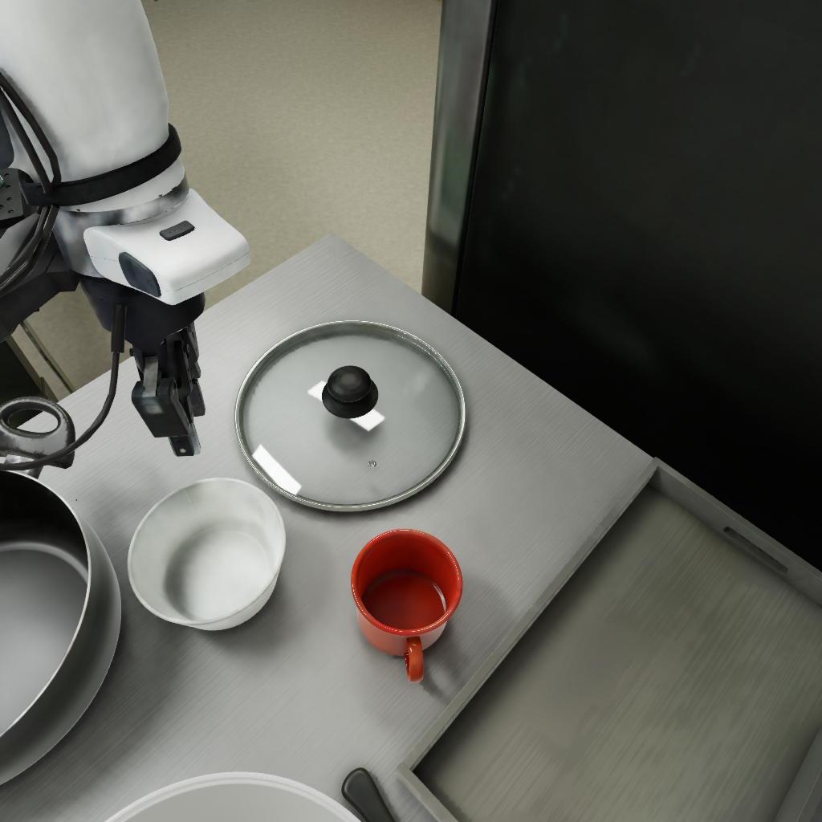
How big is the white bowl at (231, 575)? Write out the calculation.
True size ≈ 13.2 cm
Edge pixels: (184, 625), (228, 478)
Apparent size = √((228 − 184)² + (625 − 478)²) = 153 px
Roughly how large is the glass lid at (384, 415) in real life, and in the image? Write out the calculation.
True size ≈ 24.7 cm
Edge pixels: (233, 415), (466, 415)
Apparent size = 466 − 233 = 233 px
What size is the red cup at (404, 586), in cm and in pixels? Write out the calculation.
True size ≈ 10.8 cm
Edge pixels: (375, 647), (430, 534)
Apparent size = √((430 − 375)² + (647 − 534)²) = 126 px
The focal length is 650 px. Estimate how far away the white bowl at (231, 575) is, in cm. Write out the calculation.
Distance from the camera = focal length × true size ÷ apparent size = 650 × 13.2 ÷ 153 = 56.1 cm
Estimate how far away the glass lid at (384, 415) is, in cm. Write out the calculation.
Distance from the camera = focal length × true size ÷ apparent size = 650 × 24.7 ÷ 233 = 68.9 cm
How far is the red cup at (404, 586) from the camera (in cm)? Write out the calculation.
Distance from the camera = focal length × true size ÷ apparent size = 650 × 10.8 ÷ 126 = 55.7 cm
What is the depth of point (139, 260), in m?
0.376
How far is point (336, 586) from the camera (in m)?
0.601
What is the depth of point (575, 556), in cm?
58.4
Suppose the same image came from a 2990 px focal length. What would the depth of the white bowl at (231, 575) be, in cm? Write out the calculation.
Distance from the camera = focal length × true size ÷ apparent size = 2990 × 13.2 ÷ 153 = 258.0 cm
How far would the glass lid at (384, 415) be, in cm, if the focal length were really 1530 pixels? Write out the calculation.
Distance from the camera = focal length × true size ÷ apparent size = 1530 × 24.7 ÷ 233 = 162.2 cm
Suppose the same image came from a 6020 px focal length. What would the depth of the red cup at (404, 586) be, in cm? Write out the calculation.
Distance from the camera = focal length × true size ÷ apparent size = 6020 × 10.8 ÷ 126 = 516.0 cm
